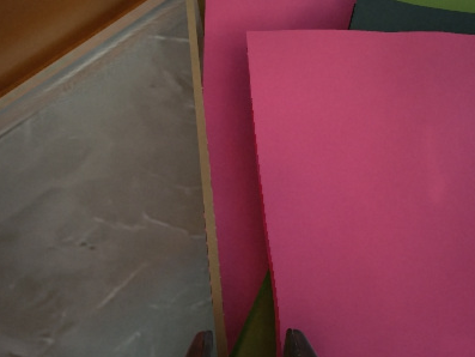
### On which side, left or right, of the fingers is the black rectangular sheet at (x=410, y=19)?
right

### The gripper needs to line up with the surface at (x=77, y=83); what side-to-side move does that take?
9.1 cm left

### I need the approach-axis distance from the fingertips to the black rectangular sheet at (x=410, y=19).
7.3 cm

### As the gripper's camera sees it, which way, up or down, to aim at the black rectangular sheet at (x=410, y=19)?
up

